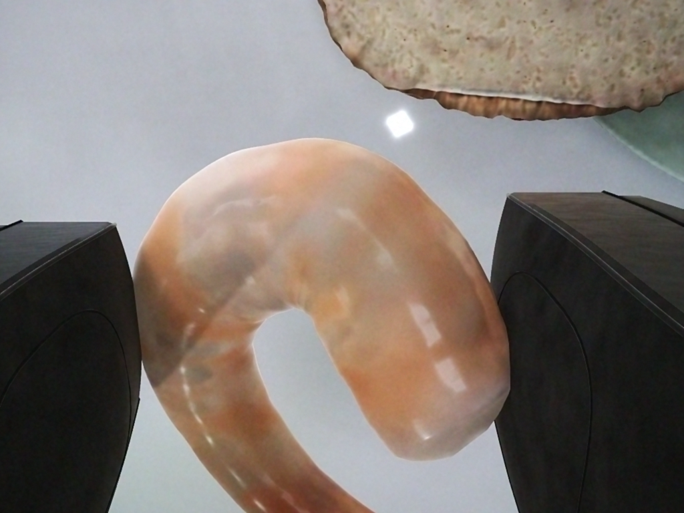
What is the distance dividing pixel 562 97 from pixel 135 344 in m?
0.13

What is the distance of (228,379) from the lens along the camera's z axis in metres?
0.08

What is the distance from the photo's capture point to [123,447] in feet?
0.23

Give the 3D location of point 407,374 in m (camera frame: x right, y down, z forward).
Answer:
(0.005, 0.009, 0.065)

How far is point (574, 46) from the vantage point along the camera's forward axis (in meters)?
0.17

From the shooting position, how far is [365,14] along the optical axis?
172 millimetres

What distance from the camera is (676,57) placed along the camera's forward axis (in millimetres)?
168

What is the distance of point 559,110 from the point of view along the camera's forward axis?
17.8 centimetres

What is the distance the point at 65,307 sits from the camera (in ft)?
0.20

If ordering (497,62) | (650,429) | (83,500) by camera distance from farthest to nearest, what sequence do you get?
1. (497,62)
2. (83,500)
3. (650,429)

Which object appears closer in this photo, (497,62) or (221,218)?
(221,218)

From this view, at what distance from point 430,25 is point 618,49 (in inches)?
1.54

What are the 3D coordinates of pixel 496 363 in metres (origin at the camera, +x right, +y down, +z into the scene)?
(0.012, 0.009, 0.065)

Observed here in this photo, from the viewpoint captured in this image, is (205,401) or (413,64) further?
(413,64)

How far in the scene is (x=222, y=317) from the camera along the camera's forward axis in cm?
7.6

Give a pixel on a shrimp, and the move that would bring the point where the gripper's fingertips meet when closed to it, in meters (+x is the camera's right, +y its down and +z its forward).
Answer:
(445, 373), offset (0.011, 0.005, -0.019)
